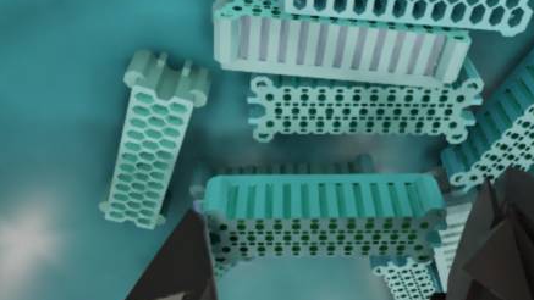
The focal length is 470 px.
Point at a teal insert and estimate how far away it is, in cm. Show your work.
Pixel: (391, 229)
Opposite edges: (324, 174), (324, 255)
Size in pixels = 255 − 174 = 81 px
Physical size ≈ 1.8 cm
Depth = focal length × physical size / size in pixels = 470 × 1.8 / 81 = 10.4 cm
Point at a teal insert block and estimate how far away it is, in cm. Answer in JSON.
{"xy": [133, 184], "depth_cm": 12.2}
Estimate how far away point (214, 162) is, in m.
0.133
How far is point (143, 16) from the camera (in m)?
0.105
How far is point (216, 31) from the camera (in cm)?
9.0
